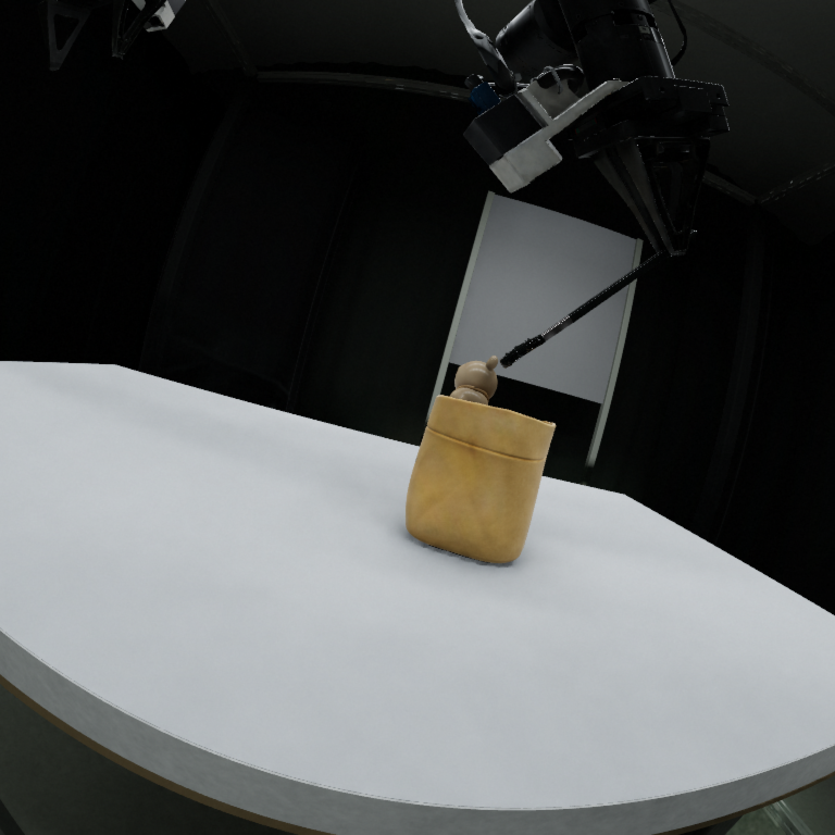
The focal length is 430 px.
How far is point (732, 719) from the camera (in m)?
0.097
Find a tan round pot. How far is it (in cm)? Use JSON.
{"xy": [470, 518], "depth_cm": 20.6}
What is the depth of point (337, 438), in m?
0.462
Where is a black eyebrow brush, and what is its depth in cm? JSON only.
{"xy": [586, 309], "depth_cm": 23.3}
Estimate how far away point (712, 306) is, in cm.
166.2
